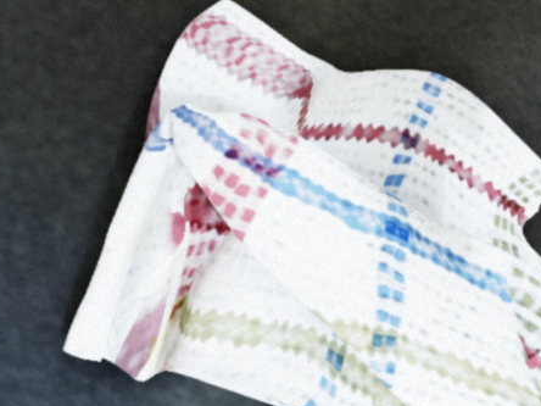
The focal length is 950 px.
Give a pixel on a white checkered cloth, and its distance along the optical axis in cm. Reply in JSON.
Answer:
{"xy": [257, 143], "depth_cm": 21.4}

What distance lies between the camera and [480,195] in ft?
0.927

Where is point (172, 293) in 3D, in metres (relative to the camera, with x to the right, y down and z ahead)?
(-0.023, 0.022, 0.229)

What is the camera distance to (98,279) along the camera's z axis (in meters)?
0.223

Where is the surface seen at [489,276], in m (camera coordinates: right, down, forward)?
(0.057, 0.019, 0.243)

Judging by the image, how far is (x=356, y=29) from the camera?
12.07 inches

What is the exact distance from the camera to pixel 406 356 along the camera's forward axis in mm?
220

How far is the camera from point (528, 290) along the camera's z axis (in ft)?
0.809

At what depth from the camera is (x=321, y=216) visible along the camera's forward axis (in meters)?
0.217

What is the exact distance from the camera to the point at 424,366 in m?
0.221

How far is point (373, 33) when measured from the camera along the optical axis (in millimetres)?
308
